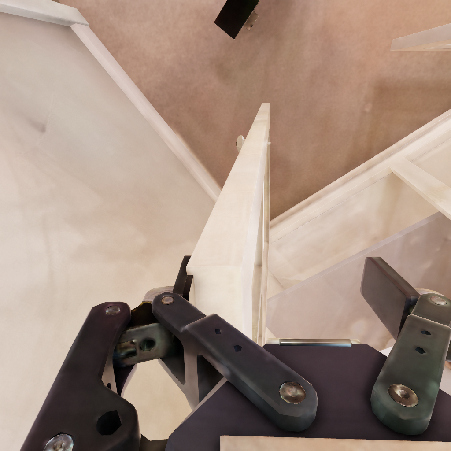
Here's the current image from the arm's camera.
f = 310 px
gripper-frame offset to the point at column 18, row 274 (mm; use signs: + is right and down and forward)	(-303, +121, +200)
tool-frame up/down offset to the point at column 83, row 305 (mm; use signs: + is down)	+192
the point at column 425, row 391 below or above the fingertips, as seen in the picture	below
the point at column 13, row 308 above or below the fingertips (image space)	below
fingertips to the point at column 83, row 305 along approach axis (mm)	233
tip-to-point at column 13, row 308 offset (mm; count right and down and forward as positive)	(-291, +147, +162)
